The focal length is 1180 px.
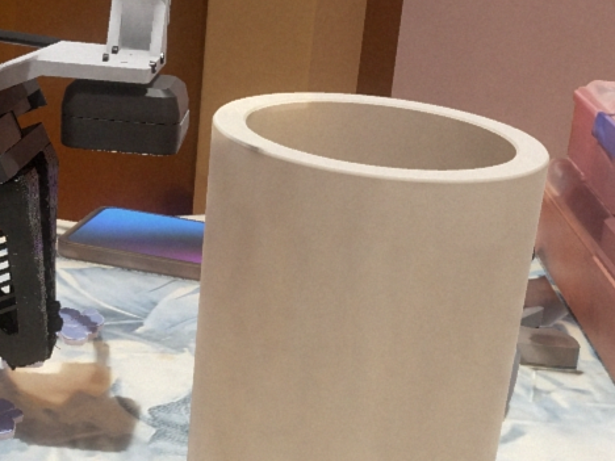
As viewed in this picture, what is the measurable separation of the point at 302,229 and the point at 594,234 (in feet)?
1.213

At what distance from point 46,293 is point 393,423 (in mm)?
184

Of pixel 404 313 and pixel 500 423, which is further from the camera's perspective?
pixel 500 423

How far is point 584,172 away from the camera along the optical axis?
0.731 meters

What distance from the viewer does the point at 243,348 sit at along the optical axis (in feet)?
1.116

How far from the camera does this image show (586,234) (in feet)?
2.161

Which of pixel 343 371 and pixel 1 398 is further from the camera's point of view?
pixel 1 398

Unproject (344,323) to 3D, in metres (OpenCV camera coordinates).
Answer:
(0.010, 0.026, 0.323)

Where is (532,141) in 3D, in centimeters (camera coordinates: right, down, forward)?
(7.0, -2.8, 36.6)

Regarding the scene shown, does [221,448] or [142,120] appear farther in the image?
[142,120]

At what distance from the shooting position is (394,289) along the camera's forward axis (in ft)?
1.049

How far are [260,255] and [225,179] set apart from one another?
25mm

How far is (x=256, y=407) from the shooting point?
34.1cm

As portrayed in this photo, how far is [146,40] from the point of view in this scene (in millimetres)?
441

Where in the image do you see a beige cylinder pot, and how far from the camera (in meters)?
(393, 415), 0.333 meters

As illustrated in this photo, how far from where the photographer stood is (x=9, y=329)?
1.494ft

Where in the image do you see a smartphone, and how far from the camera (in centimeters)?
[105, 227], 69.4 centimeters

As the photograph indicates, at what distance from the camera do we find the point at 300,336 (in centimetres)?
32.8

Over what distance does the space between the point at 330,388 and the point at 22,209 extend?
0.496 ft
